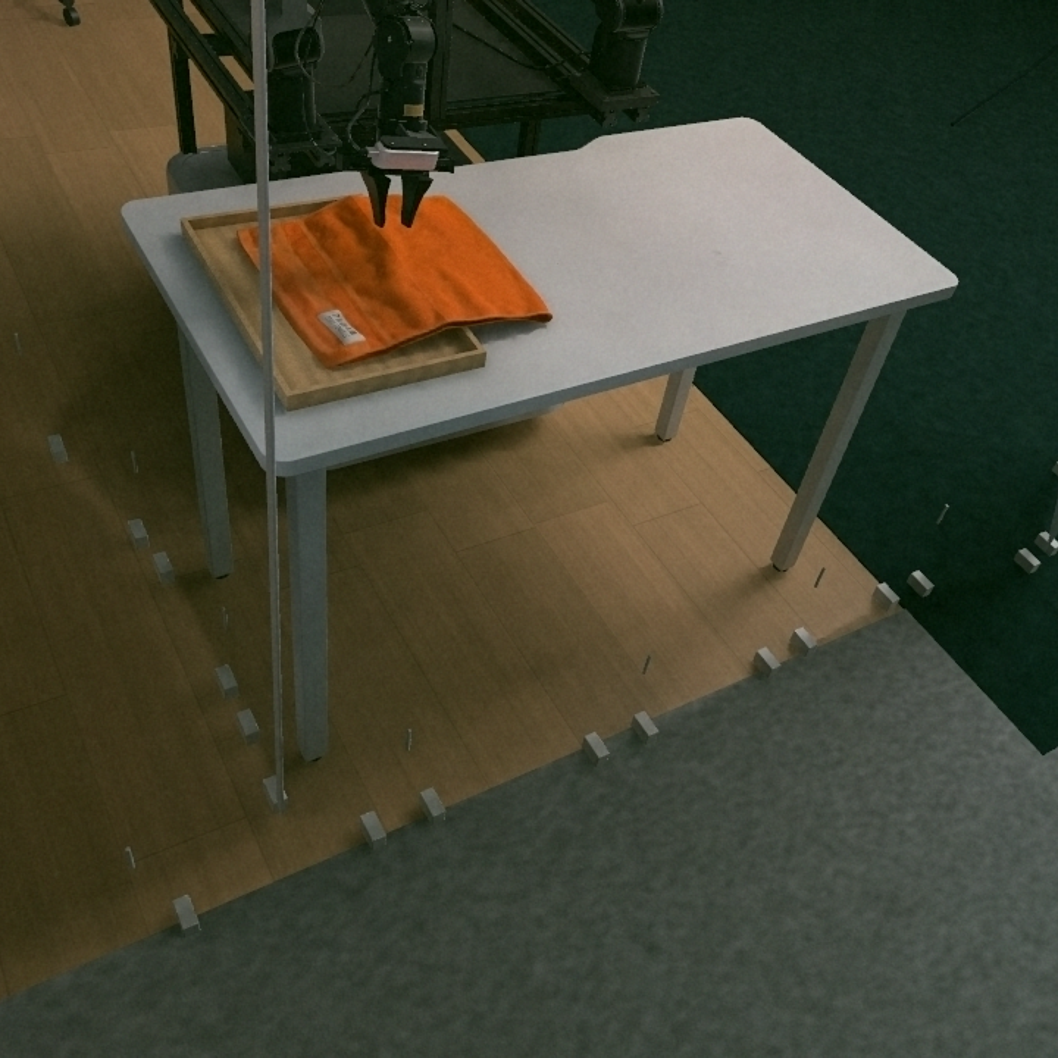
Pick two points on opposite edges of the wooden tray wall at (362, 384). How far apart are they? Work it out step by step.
True size ≈ 26.1 cm
Edges: (285, 402), (480, 358)
Size in pixels = √((480 - 285)² + (402 - 358)²) = 200 px
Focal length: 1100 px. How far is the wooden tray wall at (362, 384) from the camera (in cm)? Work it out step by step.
Depth = focal length × true size / size in pixels = 1100 × 26.1 / 200 = 143.6 cm
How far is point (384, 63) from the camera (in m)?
1.38
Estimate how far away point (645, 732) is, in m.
1.97
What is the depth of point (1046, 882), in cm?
193.0
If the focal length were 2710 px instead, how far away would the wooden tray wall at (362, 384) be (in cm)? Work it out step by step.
Depth = focal length × true size / size in pixels = 2710 × 26.1 / 200 = 353.7 cm
